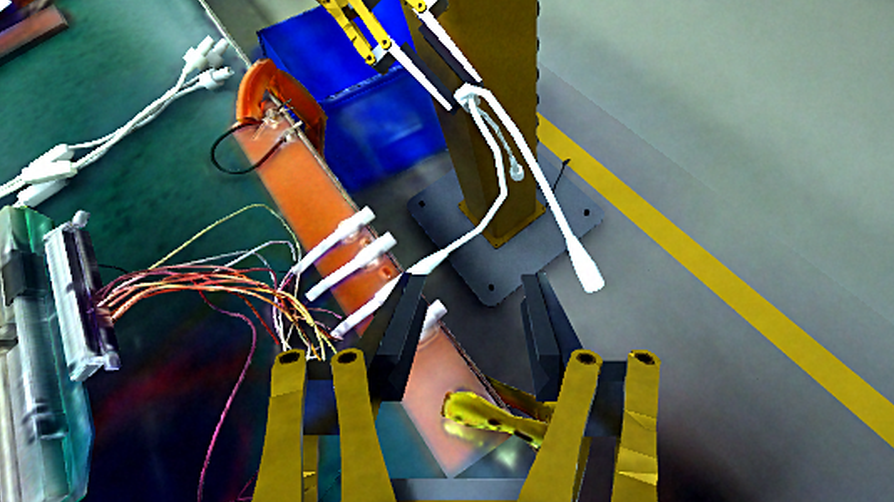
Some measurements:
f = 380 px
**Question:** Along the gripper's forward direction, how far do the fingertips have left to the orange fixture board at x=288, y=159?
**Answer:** 20.8 cm.

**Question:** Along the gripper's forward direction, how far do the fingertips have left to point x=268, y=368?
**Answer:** 6.8 cm.

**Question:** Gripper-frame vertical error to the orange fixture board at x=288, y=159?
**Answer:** Up 4.0 cm.

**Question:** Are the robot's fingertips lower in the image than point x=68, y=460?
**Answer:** No.

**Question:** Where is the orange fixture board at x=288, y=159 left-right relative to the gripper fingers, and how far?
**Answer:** Left 19.3 cm.

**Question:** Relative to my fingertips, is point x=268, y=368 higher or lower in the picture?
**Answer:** Lower.

